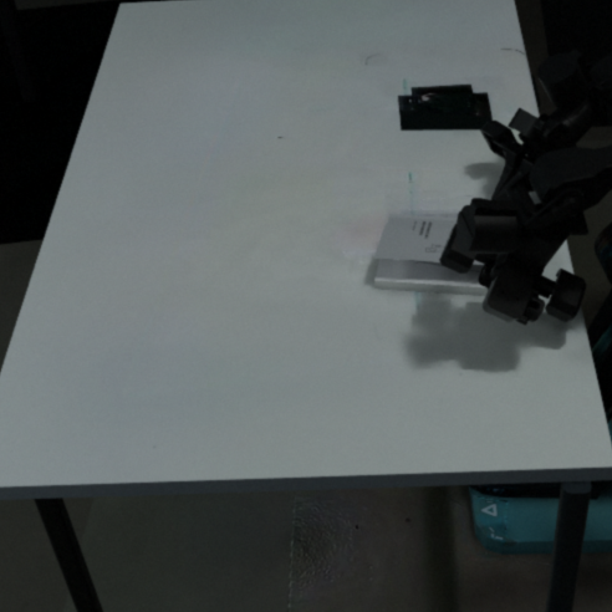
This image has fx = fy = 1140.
(1) Estimate how far the teal slab at pixel 529,531 lies from the point at 520,571 in the physical scene.
Solution: 0.07 m.
(2) Which of the point at 289,275 or the teal slab at pixel 529,531 is the shorter distance from the camera?
Solution: The point at 289,275.
(3) Which one is deeper in the image, the point at 530,561 or the point at 412,292?
Solution: The point at 530,561.
(4) How far away from the viewer does the point at 171,465 sit?
Solution: 1.40 m.
(5) the depth at the point at 241,172?
Solution: 1.83 m.
(6) Range to the point at 520,571?
Solution: 2.11 m.
(7) Checking: how far is the point at 289,275 from the point at 530,561?
Solution: 0.83 m.
